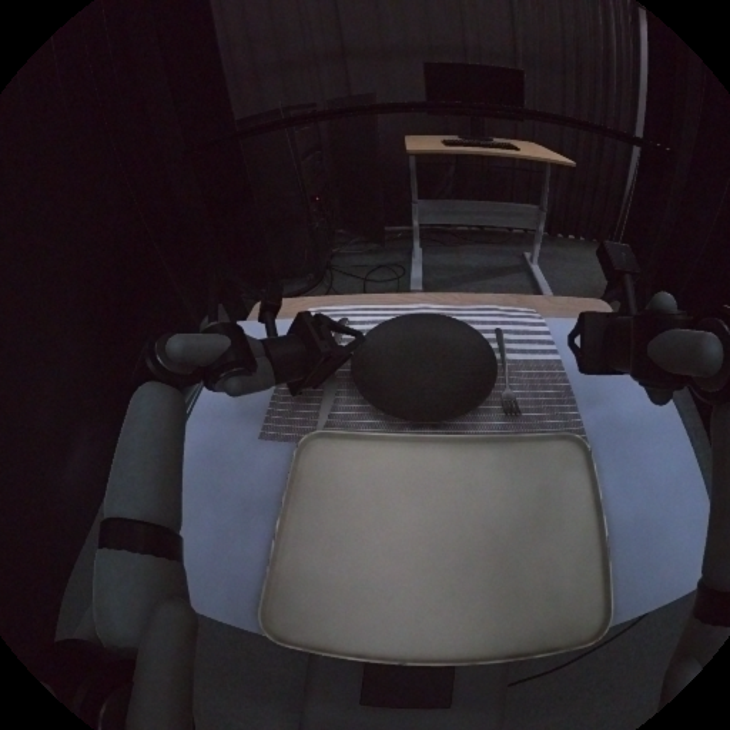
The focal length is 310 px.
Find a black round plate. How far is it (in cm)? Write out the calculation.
Location: (439, 382)
Edge pixels: (350, 369), (497, 369)
Size in pixels = 497 - 350 = 147 px
Real size ~ 20.8 cm
Distance = focal length * real size / size in pixels = 310 * 20.8 / 147 = 43.9 cm
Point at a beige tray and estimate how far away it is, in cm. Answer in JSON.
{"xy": [522, 581], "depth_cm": 24.2}
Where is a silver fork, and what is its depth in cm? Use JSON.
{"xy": [508, 395], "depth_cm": 40.2}
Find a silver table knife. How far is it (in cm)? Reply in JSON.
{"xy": [330, 391], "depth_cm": 44.5}
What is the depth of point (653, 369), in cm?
15.3
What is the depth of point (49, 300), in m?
0.72
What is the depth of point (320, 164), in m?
1.68
